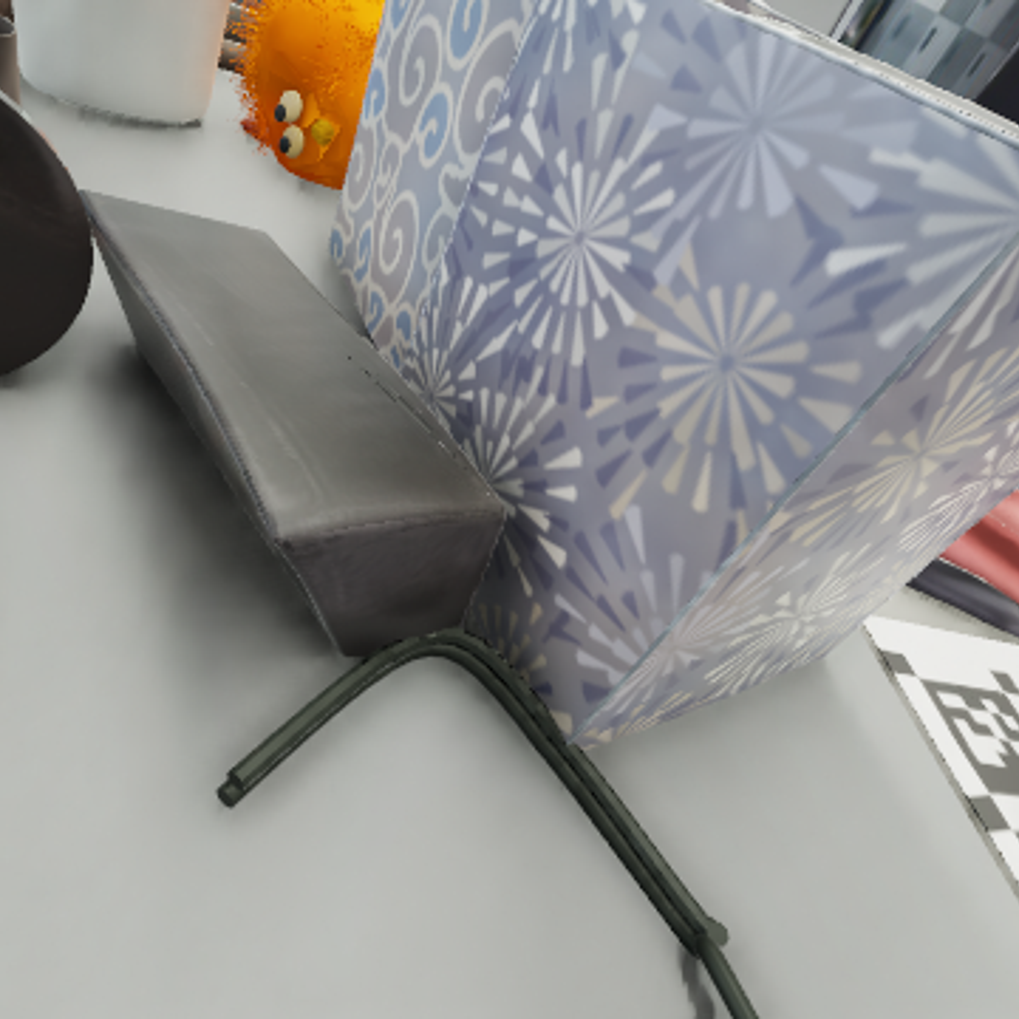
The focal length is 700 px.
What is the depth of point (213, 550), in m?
0.17
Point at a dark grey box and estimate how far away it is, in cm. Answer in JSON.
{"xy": [287, 383], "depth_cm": 13.8}
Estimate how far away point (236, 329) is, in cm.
15.0
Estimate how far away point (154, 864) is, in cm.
11.6
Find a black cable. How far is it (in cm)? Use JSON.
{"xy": [604, 816], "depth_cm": 14.7}
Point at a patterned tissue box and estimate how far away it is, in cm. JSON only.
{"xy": [694, 363], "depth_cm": 11.6}
